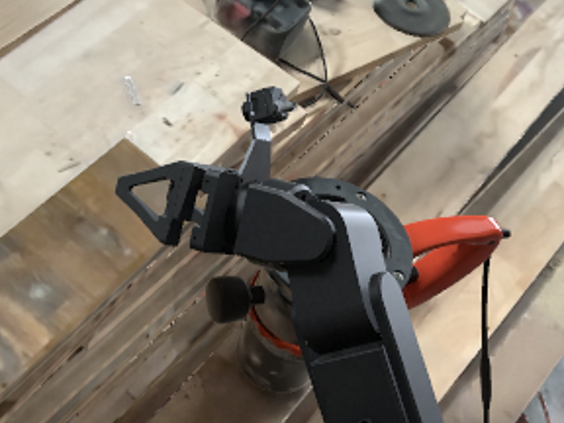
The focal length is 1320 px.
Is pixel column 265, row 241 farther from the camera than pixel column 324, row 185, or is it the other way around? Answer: pixel column 324, row 185
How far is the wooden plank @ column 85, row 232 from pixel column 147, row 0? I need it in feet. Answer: approx. 1.1 ft
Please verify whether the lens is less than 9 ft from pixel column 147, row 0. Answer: yes
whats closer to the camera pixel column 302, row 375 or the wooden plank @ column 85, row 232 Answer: the wooden plank @ column 85, row 232
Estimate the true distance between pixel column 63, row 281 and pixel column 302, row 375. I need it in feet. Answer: approx. 1.4 ft
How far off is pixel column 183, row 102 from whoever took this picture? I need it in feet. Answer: approx. 4.3 ft
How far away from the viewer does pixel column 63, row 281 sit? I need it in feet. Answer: approx. 3.7 ft
